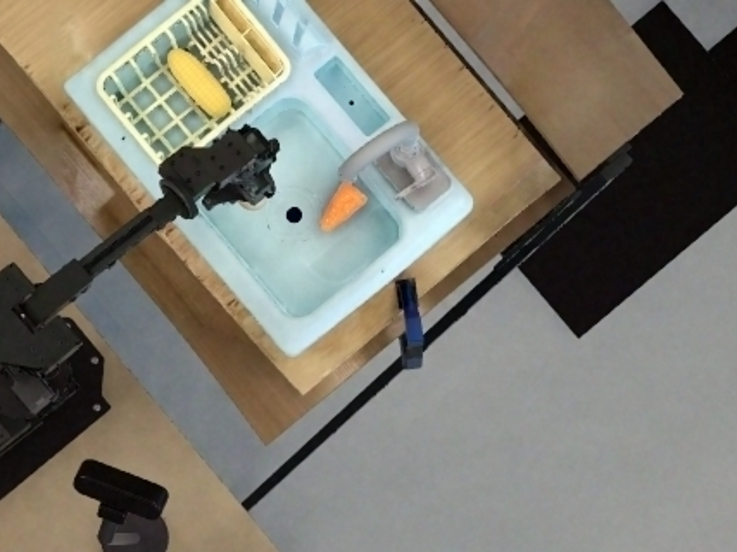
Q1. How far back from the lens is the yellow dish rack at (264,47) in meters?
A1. 2.46

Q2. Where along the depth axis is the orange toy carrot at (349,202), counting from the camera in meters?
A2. 2.47

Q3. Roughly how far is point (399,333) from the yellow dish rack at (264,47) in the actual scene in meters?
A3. 0.35

